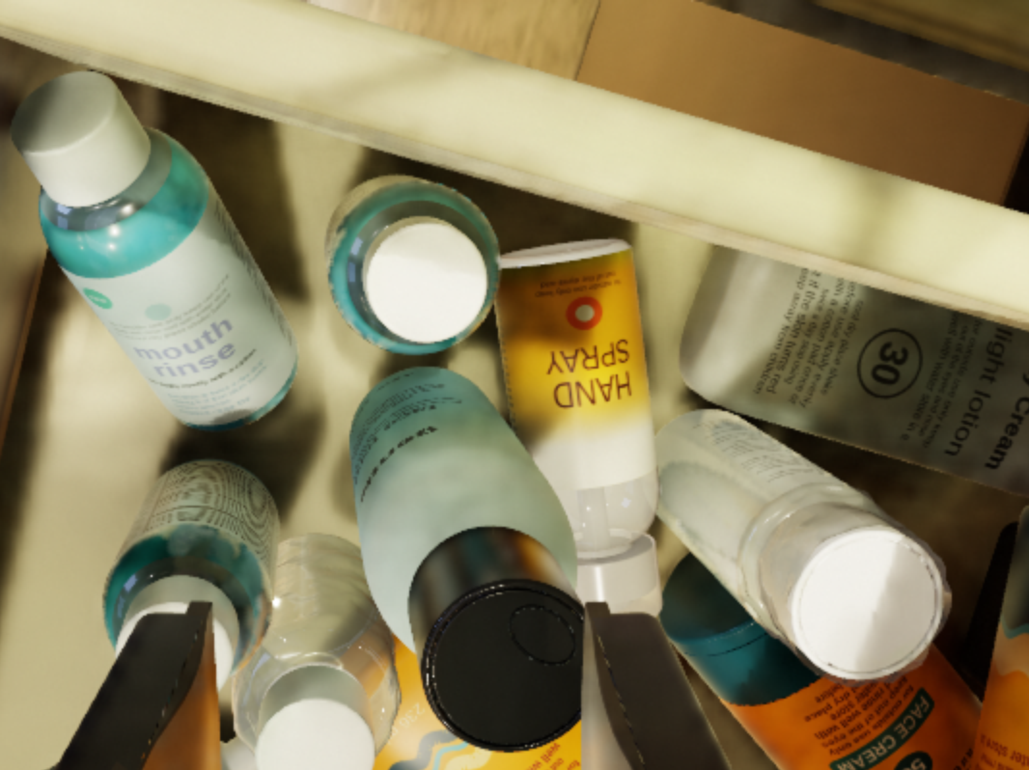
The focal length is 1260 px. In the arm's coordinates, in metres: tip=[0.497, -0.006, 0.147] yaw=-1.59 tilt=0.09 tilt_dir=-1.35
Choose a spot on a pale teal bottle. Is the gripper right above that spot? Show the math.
Pale teal bottle: at (398, 437)
Spot straight below the gripper: (337, 358)
Gap right in the image ~ 0.010 m
Gap up in the image ~ -0.006 m
Image right, in the arm's axes = (cos(yaw), sin(yaw)) = (cos(-1.59), sin(-1.59)) = (-0.019, -1.000)
Image up, in the arm's axes = (-sin(yaw), cos(yaw)) = (1.000, -0.019)
Move = gap right * image right + gap up * image up = 0.010 * (-0.019, -1.000) + (-0.006) * (1.000, -0.019) = (-0.006, -0.010) m
Target = tip + move = (0.497, -0.006) + (-0.006, -0.010) = (0.491, -0.016) m
Distance to move = sqrt((-0.006)**2 + (-0.010)**2) = 0.012 m
Lined up (within 0.02 m)? 0.012 < 0.02, so yes
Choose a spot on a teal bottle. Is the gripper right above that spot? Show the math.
Teal bottle: at (188, 290)
Spot straight below the gripper: (337, 358)
Gap right in the image ~ -0.032 m
Gap up in the image ~ 0.023 m
Image right, in the arm's axes = (cos(yaw), sin(yaw)) = (cos(-1.59), sin(-1.59)) = (-0.019, -1.000)
Image up, in the arm's axes = (-sin(yaw), cos(yaw)) = (1.000, -0.019)
Move = gap right * image right + gap up * image up = -0.032 * (-0.019, -1.000) + 0.023 * (1.000, -0.019) = (0.024, 0.032) m
Target = tip + move = (0.497, -0.006) + (0.024, 0.032) = (0.521, 0.026) m
Distance to move = sqrt(0.024**2 + 0.032**2) = 0.040 m
Lined up (within 0.02 m)? 0.040 >= 0.02, so no
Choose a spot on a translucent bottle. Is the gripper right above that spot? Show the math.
Translucent bottle: at (701, 477)
Spot straight below the gripper: (337, 358)
Gap right in the image ~ 0.082 m
Gap up in the image ~ -0.022 m
Image right, in the arm's axes = (cos(yaw), sin(yaw)) = (cos(-1.59), sin(-1.59)) = (-0.019, -1.000)
Image up, in the arm's axes = (-sin(yaw), cos(yaw)) = (1.000, -0.019)
Move = gap right * image right + gap up * image up = 0.082 * (-0.019, -1.000) + (-0.022) * (1.000, -0.019) = (-0.024, -0.082) m
Target = tip + move = (0.497, -0.006) + (-0.024, -0.082) = (0.473, -0.088) m
Distance to move = sqrt((-0.024)**2 + (-0.082)**2) = 0.085 m
Lined up (within 0.02 m)? 0.085 >= 0.02, so no
